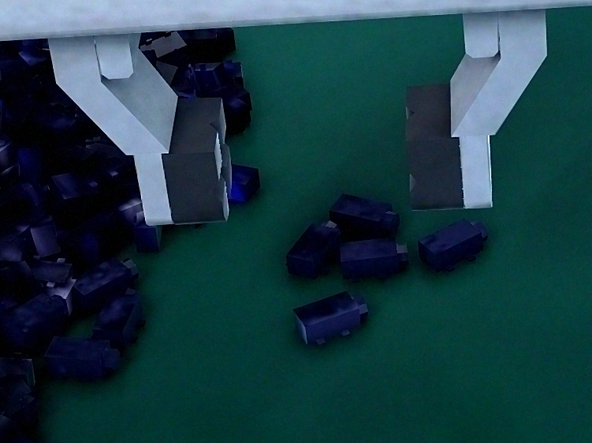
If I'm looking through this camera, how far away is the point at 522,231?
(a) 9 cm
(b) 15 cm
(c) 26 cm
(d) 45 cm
d
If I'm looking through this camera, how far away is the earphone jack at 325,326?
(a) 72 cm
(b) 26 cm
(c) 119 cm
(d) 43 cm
d
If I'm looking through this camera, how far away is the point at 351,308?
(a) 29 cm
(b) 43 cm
b
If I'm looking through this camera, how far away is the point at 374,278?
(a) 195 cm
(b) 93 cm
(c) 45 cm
c
